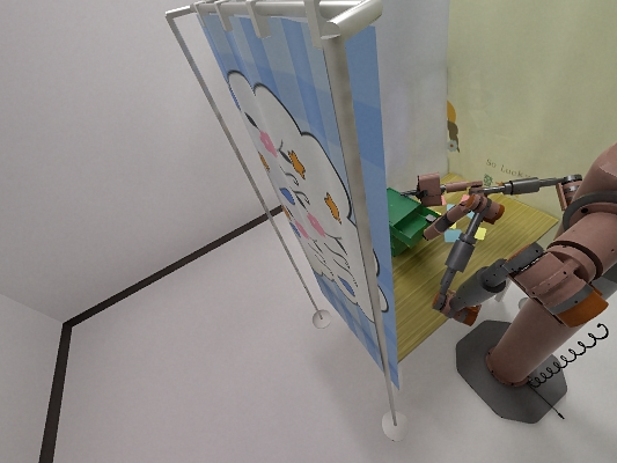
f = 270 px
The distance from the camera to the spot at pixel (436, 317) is 1002 millimeters.
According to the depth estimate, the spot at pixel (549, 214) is 1160 millimeters from the camera.
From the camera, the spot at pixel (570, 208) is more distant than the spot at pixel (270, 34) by 136 millimeters.
